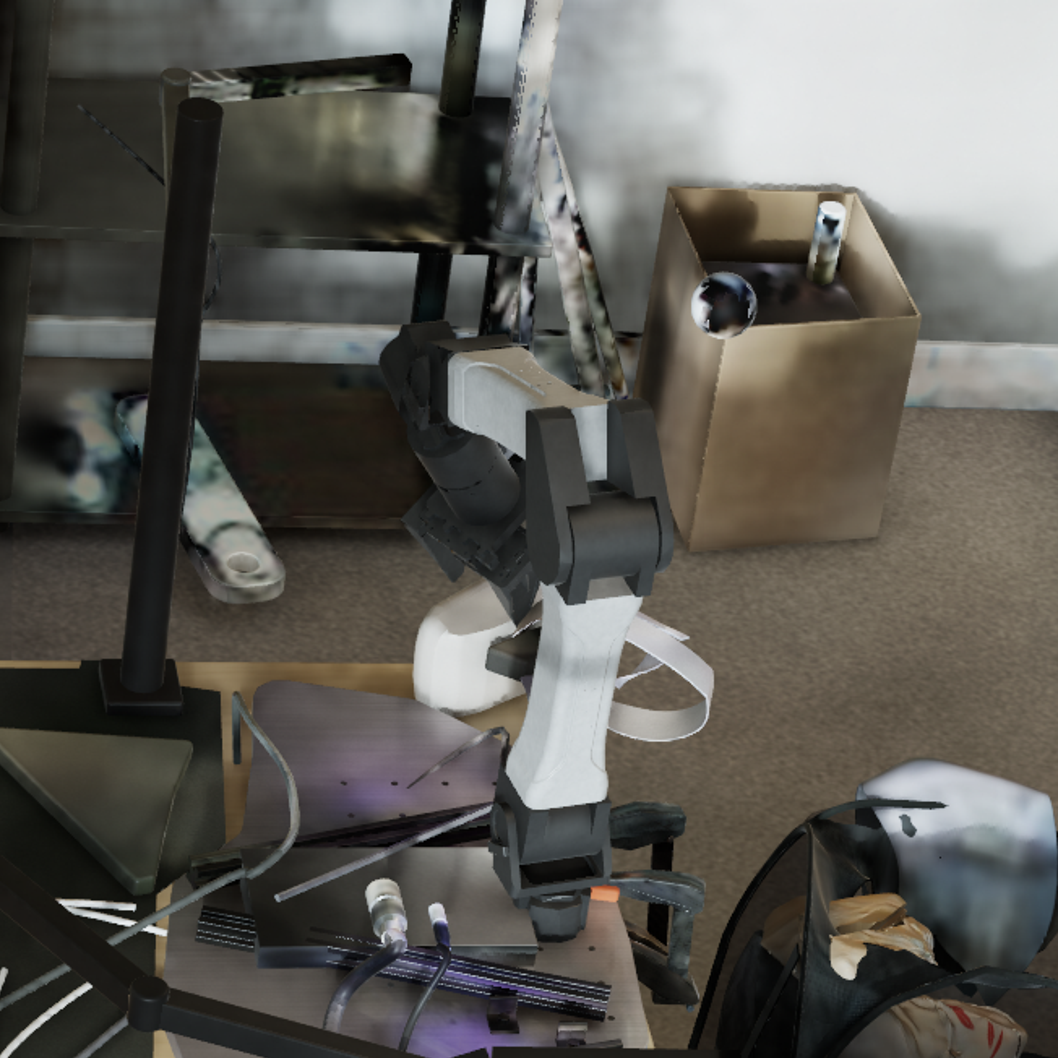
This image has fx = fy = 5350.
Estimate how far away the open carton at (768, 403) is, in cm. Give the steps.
Actual size ≈ 41.7 cm
Endpoints: (745, 548), (804, 191)
Size in the image = √((804 - 745)² + (548 - 191)²) = 362 px
Depth = focal length · actual size / size in the image = 5350 · 41.7 / 362 = 616.3 cm
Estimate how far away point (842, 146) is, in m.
6.028
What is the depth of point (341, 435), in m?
5.931
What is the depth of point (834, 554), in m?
5.987
